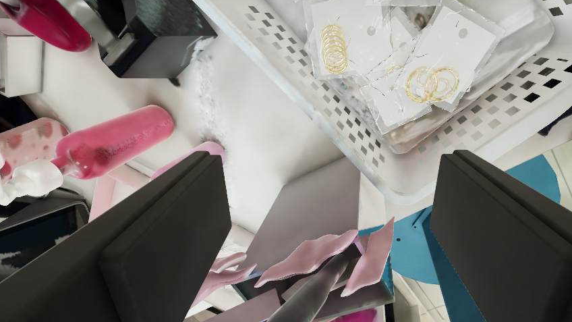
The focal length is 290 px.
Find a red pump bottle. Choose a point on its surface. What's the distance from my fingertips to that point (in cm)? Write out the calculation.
Where the fingertips would meet: at (330, 192), depth ≈ 7.8 cm
Red pump bottle: at (97, 150), depth ≈ 22.8 cm
Ahead = object depth − fingertip depth = 22.8 − 7.8 = 15.0 cm
Right of the fingertips ≈ -17.8 cm
Down from the fingertips ≈ -2.5 cm
Total distance = √(ahead² + right² + down²) = √(15.0² + (-17.8)² + (-2.5)²) = 23.4 cm
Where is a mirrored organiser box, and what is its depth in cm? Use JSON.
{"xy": [314, 264], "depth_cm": 16.5}
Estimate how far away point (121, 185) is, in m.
0.37
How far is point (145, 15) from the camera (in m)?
0.21
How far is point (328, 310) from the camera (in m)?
0.21
